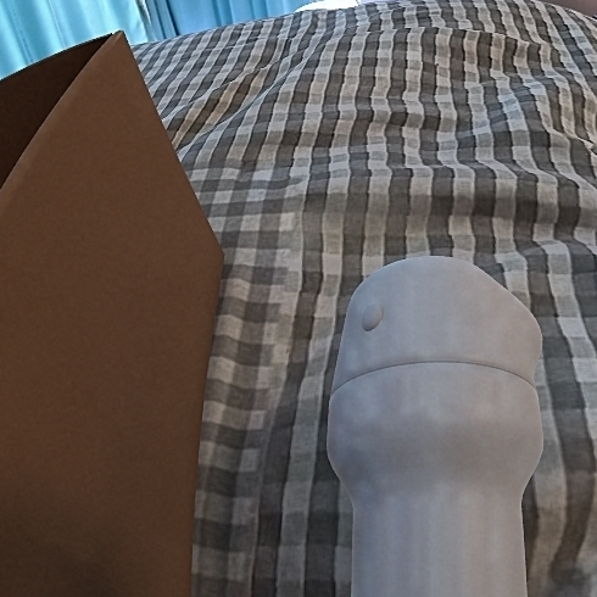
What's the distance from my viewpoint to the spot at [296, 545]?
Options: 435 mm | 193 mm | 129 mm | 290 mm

129 mm

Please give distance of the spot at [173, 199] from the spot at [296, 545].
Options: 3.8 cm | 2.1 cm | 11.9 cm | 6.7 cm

11.9 cm

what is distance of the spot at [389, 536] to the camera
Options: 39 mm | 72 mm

72 mm

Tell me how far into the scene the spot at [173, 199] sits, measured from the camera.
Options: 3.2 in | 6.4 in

6.4 in

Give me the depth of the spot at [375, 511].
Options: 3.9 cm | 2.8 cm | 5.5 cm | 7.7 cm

7.7 cm

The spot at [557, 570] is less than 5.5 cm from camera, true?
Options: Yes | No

No

